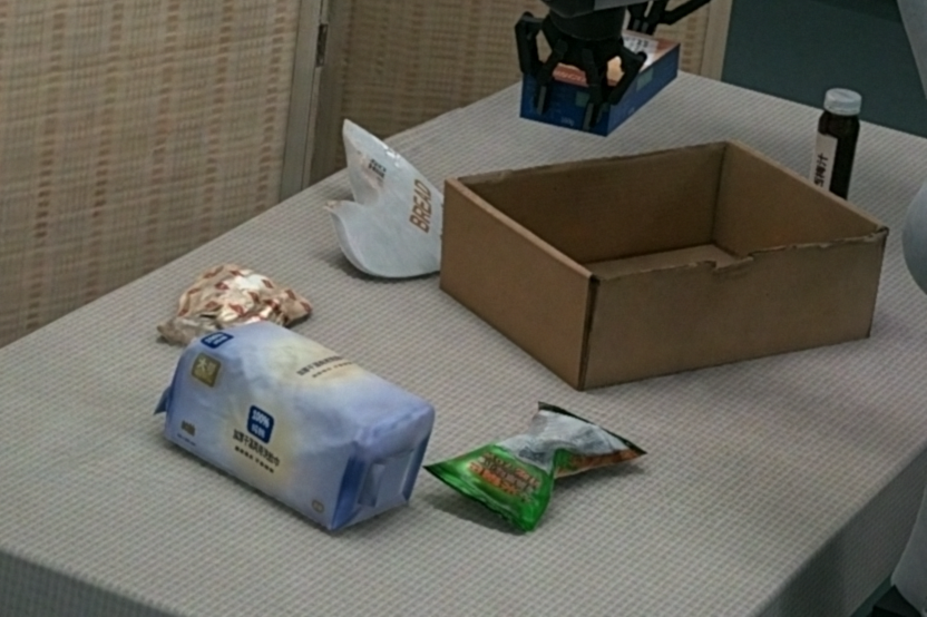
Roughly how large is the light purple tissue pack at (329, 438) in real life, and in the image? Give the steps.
Real span ≈ 23.1 cm
Edge pixels: (179, 359), (414, 484)
Span in pixels = sqrt((414 - 179)^2 + (484 - 359)^2) = 266 px
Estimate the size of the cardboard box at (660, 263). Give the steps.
Real span ≈ 43.0 cm
Edge pixels: (447, 293), (888, 233)
Span in pixels = sqrt((888 - 447)^2 + (293 - 233)^2) = 445 px
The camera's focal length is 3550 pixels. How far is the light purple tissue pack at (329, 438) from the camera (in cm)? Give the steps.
Distance = focal length * real span / span in pixels = 3550 * 23.1 / 266 = 308.3 cm
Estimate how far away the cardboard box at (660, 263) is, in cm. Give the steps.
Distance = focal length * real span / span in pixels = 3550 * 43.0 / 445 = 343.0 cm
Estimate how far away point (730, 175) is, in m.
3.618
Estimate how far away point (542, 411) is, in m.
3.182
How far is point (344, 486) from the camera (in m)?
2.960
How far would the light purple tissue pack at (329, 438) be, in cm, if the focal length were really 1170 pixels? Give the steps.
Distance = focal length * real span / span in pixels = 1170 * 23.1 / 266 = 101.6 cm
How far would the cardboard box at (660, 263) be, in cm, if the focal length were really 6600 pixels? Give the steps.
Distance = focal length * real span / span in pixels = 6600 * 43.0 / 445 = 637.8 cm
